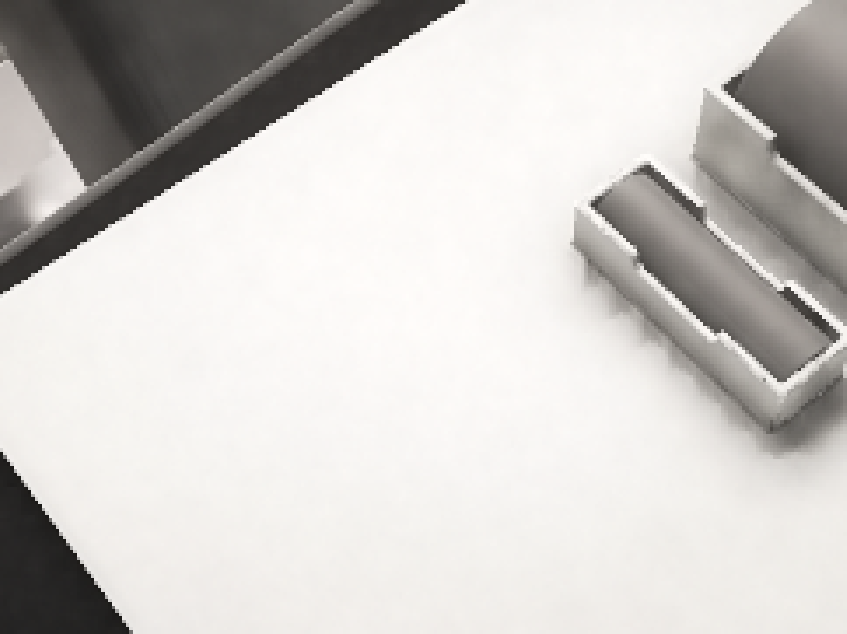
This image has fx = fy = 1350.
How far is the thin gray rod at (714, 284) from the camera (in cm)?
25.3
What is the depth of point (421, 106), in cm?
28.3
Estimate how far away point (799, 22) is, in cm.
24.7
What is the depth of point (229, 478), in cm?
24.6
